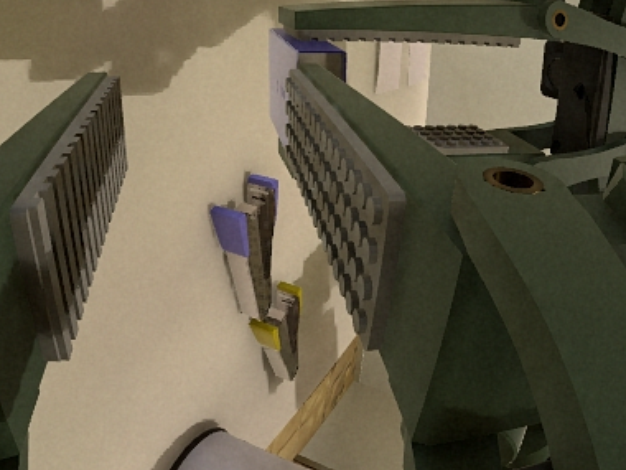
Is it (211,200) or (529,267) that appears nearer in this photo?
(529,267)

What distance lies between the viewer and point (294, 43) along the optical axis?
12.4 cm

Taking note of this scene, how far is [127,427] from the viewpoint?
26.2cm

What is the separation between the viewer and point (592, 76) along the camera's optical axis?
160 millimetres

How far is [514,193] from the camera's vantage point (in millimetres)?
45

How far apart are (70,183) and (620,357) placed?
63 millimetres

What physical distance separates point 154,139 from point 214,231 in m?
0.08

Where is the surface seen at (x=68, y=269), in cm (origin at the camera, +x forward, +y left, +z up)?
(6.4, 3.1, -0.5)

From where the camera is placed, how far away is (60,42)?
0.16 m

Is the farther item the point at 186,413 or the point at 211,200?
the point at 186,413

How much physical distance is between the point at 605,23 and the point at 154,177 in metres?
0.19

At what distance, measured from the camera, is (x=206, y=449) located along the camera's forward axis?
0.32 metres

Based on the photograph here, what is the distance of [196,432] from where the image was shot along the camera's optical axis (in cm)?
33.4

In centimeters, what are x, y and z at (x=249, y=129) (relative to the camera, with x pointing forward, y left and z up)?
(29.6, 3.5, 5.9)

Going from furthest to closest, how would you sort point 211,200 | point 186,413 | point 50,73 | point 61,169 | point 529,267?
point 186,413, point 211,200, point 50,73, point 61,169, point 529,267

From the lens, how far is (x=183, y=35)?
0.736 ft
